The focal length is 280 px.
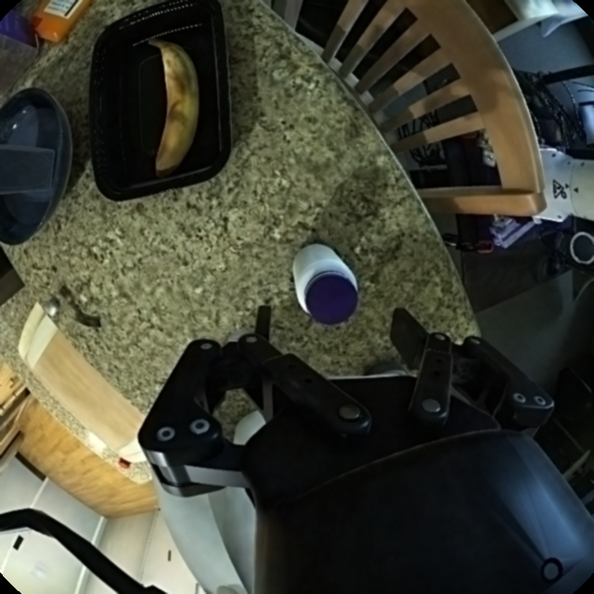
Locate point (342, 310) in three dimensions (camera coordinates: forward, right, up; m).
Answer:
(0.209, 0.035, -0.010)

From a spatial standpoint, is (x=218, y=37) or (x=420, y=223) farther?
(x=420, y=223)

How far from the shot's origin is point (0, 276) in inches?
10.91

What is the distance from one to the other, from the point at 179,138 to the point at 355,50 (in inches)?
13.35

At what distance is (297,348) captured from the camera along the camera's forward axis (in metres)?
0.338

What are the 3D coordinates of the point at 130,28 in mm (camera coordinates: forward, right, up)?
(159, -179, 289)

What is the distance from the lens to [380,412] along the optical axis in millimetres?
78

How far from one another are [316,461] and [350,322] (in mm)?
276

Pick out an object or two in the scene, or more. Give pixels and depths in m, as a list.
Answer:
- ripe banana [185,120]: 0.211 m
- wooden chair [509,133]: 0.209 m

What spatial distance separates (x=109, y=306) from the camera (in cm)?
30.4

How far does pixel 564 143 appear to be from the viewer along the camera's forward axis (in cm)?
41.1

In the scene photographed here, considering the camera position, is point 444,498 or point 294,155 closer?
point 444,498

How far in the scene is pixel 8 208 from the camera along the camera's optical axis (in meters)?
0.220

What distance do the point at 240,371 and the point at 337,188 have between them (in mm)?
226

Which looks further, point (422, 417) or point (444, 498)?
point (422, 417)

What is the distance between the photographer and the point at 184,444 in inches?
2.38

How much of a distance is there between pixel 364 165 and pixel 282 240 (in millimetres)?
119

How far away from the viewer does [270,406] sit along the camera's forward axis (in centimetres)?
9.6
